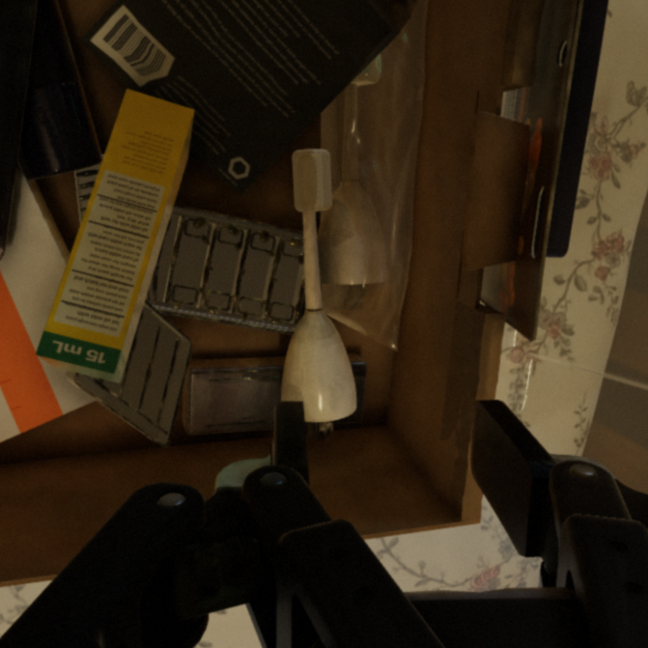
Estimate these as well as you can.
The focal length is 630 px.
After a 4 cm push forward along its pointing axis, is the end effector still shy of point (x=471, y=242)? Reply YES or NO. YES
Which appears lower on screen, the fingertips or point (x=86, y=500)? point (x=86, y=500)
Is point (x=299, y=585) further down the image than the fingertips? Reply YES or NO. YES
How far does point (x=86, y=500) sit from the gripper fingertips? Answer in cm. ~16.0 cm
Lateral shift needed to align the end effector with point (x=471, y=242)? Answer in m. 0.040 m right
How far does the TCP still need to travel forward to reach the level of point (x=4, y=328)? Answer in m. ~0.097 m
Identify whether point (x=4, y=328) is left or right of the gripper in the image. left
